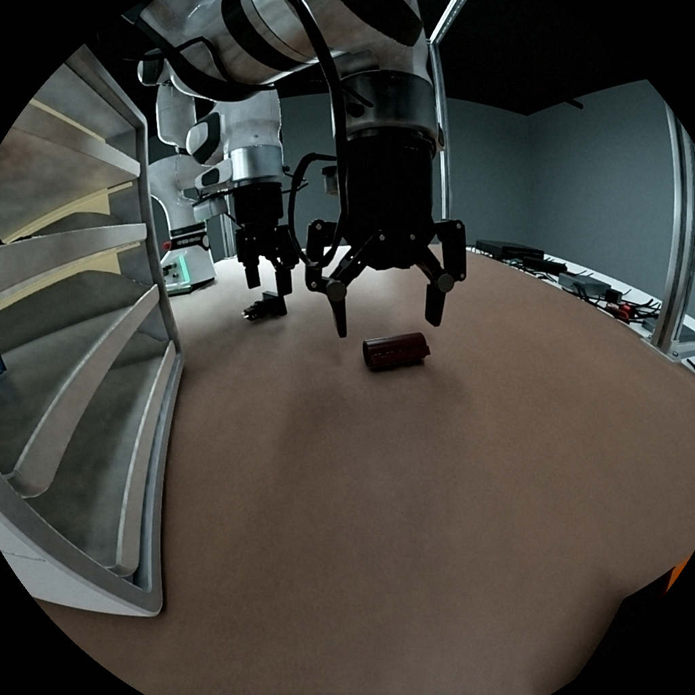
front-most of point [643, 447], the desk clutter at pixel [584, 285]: Point [643, 447]
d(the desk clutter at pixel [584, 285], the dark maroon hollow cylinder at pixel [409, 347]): 622 millimetres
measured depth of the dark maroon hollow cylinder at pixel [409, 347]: 269 millimetres
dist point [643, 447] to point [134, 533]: 359 millimetres
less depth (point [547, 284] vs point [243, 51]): Point [243, 51]
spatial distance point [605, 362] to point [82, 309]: 624 millimetres
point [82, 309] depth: 204 millimetres
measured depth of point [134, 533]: 89 millimetres
